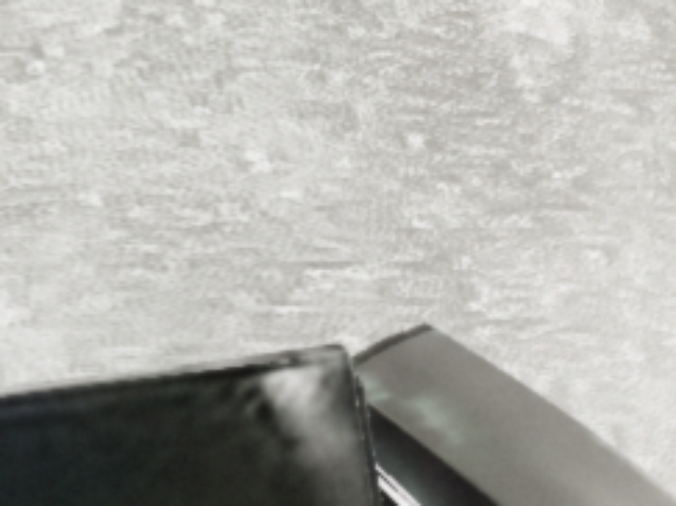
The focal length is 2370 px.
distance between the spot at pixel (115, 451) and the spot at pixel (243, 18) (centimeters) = 37.6
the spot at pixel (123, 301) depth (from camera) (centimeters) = 69.7
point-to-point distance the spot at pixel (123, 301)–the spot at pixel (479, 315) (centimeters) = 10.5
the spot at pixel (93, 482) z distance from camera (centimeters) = 46.3
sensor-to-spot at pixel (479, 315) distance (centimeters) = 69.8
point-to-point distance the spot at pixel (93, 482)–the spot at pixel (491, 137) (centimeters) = 33.2
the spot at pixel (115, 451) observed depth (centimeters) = 46.4
